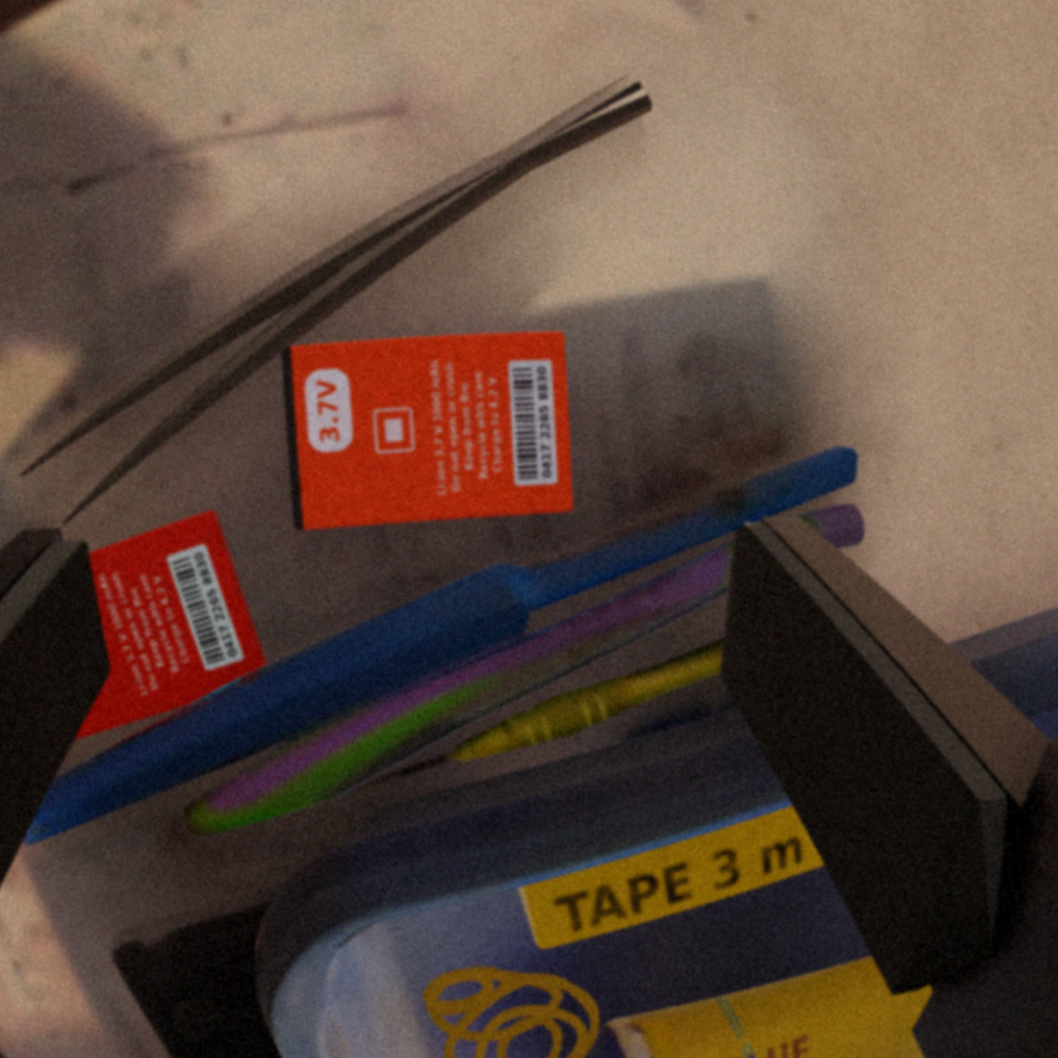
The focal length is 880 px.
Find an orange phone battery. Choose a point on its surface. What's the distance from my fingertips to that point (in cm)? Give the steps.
Where the fingertips would meet: at (411, 598), depth ~ 7.9 cm
Orange phone battery: at (488, 401), depth ~ 15.6 cm
Ahead = object depth - fingertip depth = 15.6 - 7.9 = 7.7 cm
Right of the fingertips ~ 0.9 cm
Down from the fingertips ~ -3.9 cm
Distance = sqrt(ahead**2 + right**2 + down**2) = sqrt(7.7**2 + 0.9**2 + (-3.9)**2) = 8.7 cm
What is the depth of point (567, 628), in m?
0.163
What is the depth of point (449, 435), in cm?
15.7
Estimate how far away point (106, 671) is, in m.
0.079
